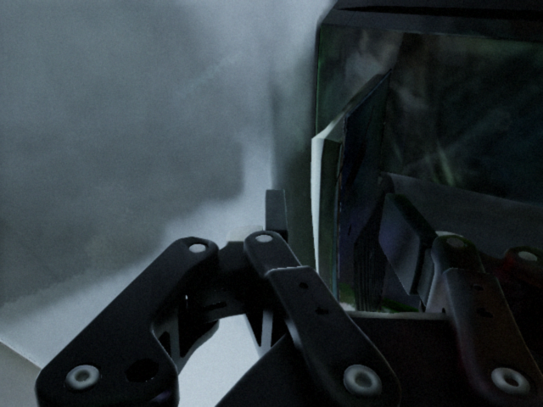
From this vantage point, how far off is the spot at (431, 392)?
(a) 81 mm
(b) 55 mm
a
From this vantage point, how far off is the spot at (252, 321)?
(a) 256 mm
(b) 179 mm
(c) 125 mm
c
From this vantage point, how far off is the spot at (251, 248)?
(a) 119 mm
(b) 193 mm
a
From this vantage point, how far off is the spot at (239, 357)?
(a) 137 mm
(b) 232 mm
b
From this vantage point, how far off is the spot at (310, 89)?
(a) 226 mm
(b) 363 mm
(c) 88 mm
(d) 141 mm
a
From this vantage point, how far off is the spot at (492, 192)?
(a) 342 mm
(b) 120 mm
(c) 577 mm
(d) 203 mm
d
How much distance separates the camera from the spot at (410, 324)?
(a) 98 mm
(b) 344 mm
(c) 183 mm
(d) 52 mm
a
